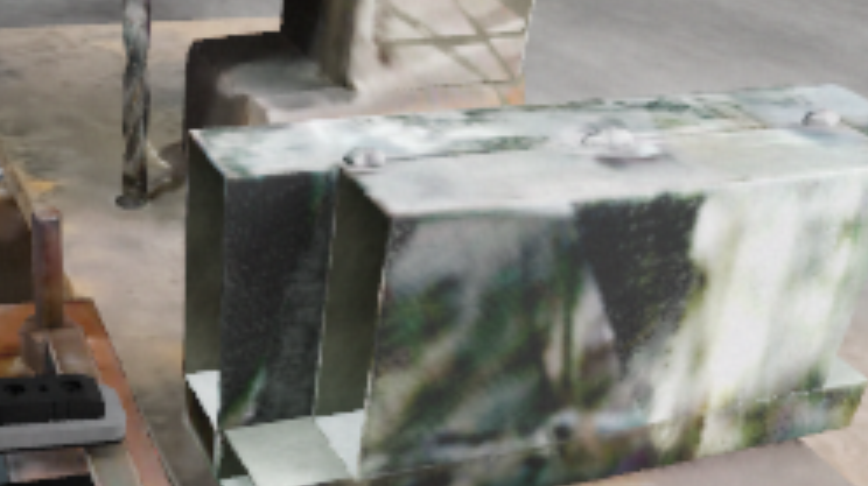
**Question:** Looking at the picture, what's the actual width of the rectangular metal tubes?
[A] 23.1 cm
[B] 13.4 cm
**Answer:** [B]

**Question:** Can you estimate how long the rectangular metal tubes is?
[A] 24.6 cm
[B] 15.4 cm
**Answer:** [A]

